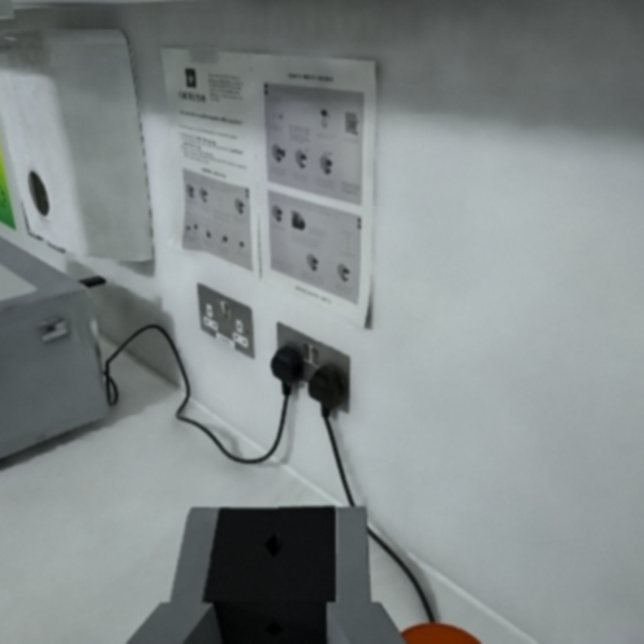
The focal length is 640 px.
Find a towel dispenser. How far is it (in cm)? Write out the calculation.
Pixel: (100, 133)
Endpoints: (58, 29), (88, 256)
Size in the image = √((88 - 58)² + (256 - 29)²) = 229 px
Actual size ≈ 34.0 cm
Depth = focal length · actual size / size in the image = 640 · 34.0 / 229 = 95.0 cm
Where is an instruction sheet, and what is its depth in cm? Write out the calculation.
Pixel: (305, 192)
Endpoints: (312, 57), (312, 303)
Size in the image = 303 - 57 = 246 px
Actual size ≈ 29.5 cm
Depth = focal length · actual size / size in the image = 640 · 29.5 / 246 = 76.7 cm
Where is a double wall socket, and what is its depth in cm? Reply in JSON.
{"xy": [223, 310], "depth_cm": 99.5}
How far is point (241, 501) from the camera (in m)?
0.920
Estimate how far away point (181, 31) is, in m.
0.873
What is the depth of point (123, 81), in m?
0.987
